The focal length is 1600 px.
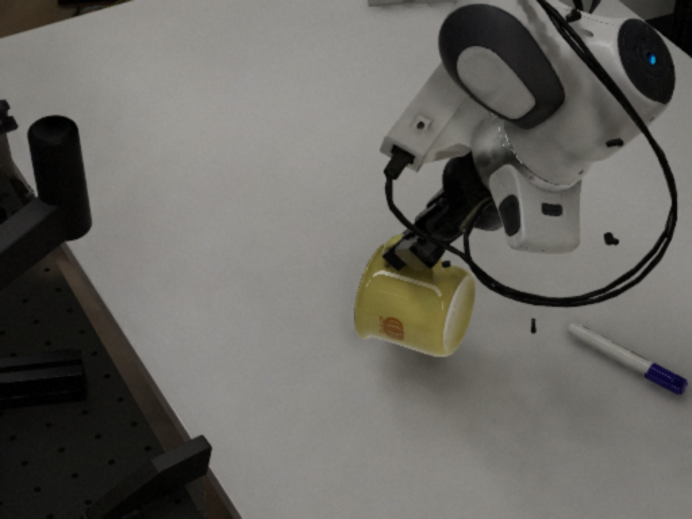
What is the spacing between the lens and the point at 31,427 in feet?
4.134

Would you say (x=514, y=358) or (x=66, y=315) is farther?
(x=514, y=358)

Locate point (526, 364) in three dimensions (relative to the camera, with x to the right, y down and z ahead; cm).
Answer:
(17.7, 10.3, 156.4)

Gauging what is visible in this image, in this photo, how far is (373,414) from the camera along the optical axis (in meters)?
1.516

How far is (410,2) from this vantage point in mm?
2056

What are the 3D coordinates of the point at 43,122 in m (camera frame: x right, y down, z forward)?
(-0.160, -0.073, 0.848)

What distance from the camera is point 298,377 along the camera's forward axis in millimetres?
1554

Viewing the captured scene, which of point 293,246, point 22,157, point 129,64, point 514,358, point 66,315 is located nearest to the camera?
point 66,315

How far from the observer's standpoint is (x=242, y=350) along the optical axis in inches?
62.32

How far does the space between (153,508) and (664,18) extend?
1.534 m

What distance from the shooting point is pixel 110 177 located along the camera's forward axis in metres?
1.795

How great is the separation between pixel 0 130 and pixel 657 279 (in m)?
0.681

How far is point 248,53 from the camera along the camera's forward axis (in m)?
1.979

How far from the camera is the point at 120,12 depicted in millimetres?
2053

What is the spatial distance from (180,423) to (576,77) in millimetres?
534

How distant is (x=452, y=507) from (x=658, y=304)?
346mm

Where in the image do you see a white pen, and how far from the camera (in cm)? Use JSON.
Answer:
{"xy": [610, 346], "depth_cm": 156.0}

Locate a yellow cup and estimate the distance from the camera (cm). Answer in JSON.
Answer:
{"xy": [431, 322], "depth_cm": 146.6}

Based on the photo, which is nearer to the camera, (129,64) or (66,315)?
(66,315)
